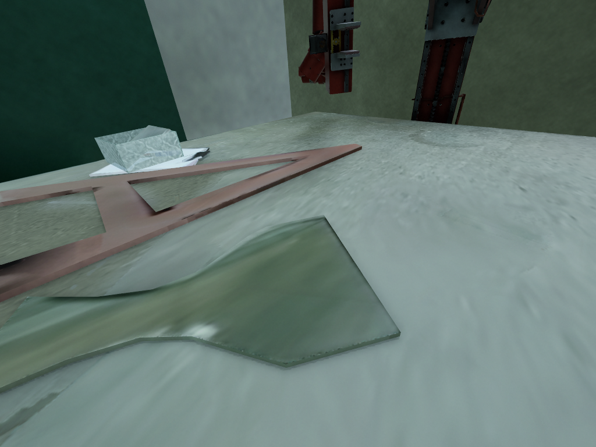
Q1. The clear textured glass box at (168, 149) is how far from the camera? Give it in m.
A1. 0.583 meters

Q2. Which is closer: the point at (120, 322), the point at (76, 245)?
A2. The point at (120, 322)

Q3. How far away does the point at (54, 184) sit from the point where this was shot? Give it in m.
A3. 0.493 meters

Q4. The point at (76, 245) and the clear textured glass box at (168, 149): distance? Give it in m.
A4. 0.350 meters

Q5. How far back from the lens is the point at (166, 290)? Give it in m.
A5. 0.233 meters

Q6. Need depth of the point at (168, 223) from the camera. Give it in m.
A6. 0.332 meters

Q7. Of the point at (93, 188) and the point at (302, 353), which is a longer way from the camera?
A7. The point at (93, 188)

